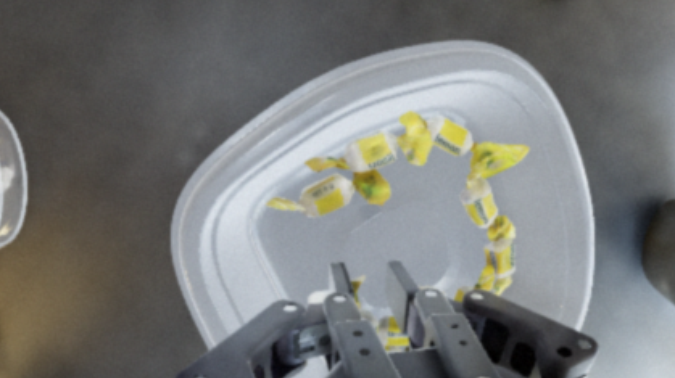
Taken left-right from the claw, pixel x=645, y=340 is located thirty-two centimetres to the right.
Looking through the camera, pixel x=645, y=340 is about twenty centimetres away.
